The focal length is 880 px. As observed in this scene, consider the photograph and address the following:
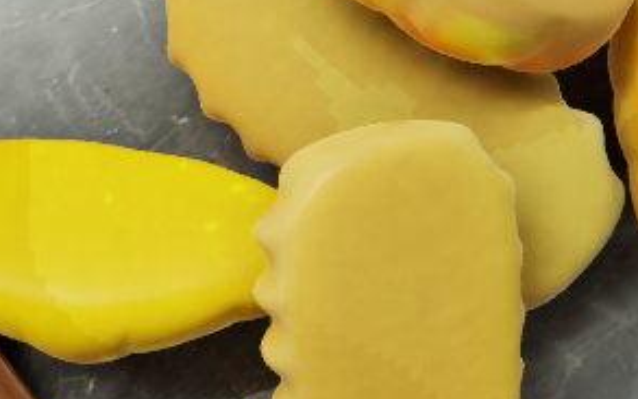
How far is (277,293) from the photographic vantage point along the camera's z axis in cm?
20.1

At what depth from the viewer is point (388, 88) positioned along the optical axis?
0.794 feet

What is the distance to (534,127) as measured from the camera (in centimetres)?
24.2

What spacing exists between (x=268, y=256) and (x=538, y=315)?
0.107 meters

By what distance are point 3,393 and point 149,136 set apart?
9.1 centimetres

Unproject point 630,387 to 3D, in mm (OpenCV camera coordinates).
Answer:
(91, 56, 276)

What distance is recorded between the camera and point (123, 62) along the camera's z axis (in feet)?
0.896

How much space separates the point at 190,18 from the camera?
0.243 m

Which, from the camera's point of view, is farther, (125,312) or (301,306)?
(125,312)

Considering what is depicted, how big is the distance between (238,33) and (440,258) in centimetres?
8.3

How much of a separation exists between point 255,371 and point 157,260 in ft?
0.188

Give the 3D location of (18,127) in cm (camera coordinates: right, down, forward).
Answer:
(-9.3, -2.3, 26.7)

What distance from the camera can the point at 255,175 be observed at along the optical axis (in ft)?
0.895

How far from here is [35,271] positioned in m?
0.222

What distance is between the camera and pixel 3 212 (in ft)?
0.749

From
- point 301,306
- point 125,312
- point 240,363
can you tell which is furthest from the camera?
point 240,363

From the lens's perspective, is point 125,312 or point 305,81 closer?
point 125,312
